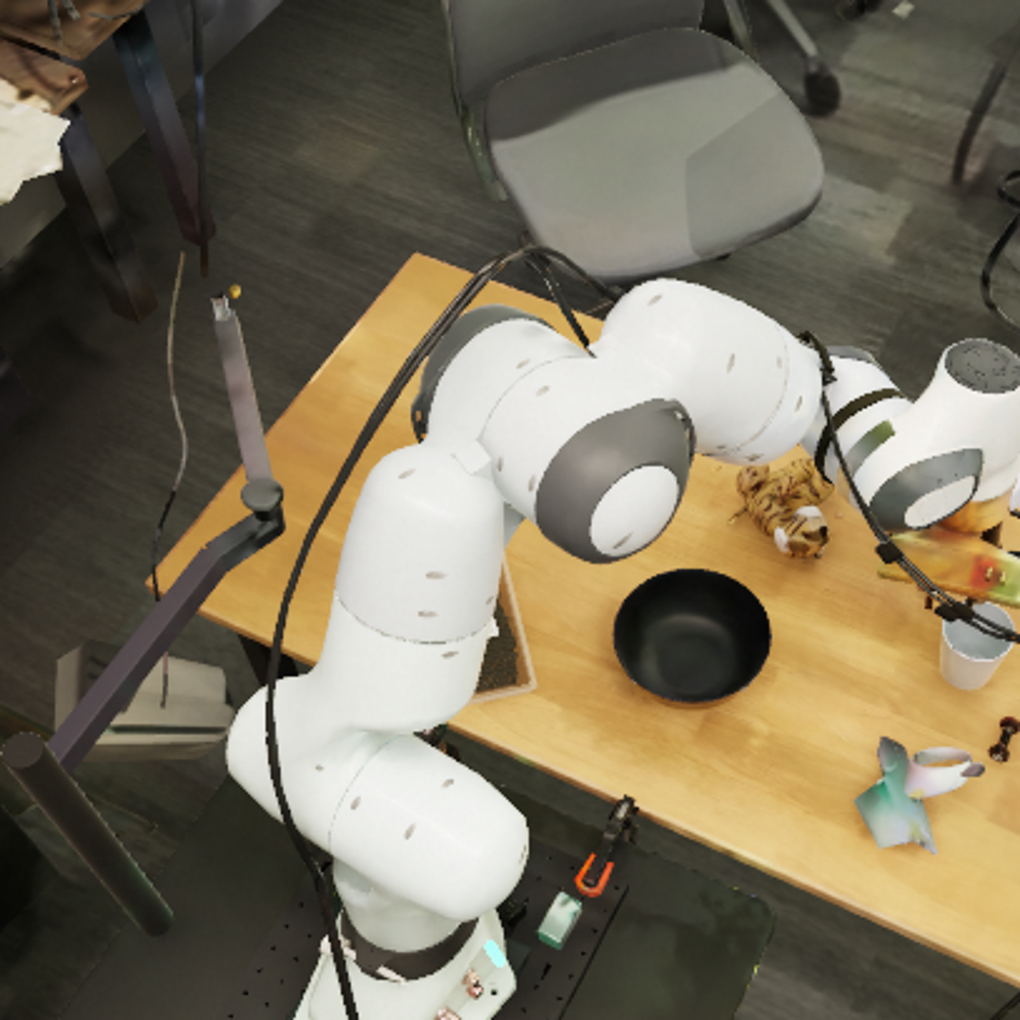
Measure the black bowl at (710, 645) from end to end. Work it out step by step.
Physical size: about 16.3 cm
Opposite edges: (639, 689), (744, 584)
Apparent size = sqrt((744 - 639)^2 + (689 - 584)^2) = 148 px
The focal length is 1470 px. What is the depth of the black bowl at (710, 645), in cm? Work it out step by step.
Depth = focal length * physical size / apparent size = 1470 * 16.3 / 148 = 161.9 cm
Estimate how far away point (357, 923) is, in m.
1.25
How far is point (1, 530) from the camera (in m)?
2.66
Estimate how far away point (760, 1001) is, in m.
2.20
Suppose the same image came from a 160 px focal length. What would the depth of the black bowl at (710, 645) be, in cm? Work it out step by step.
Depth = focal length * physical size / apparent size = 160 * 16.3 / 148 = 17.6 cm
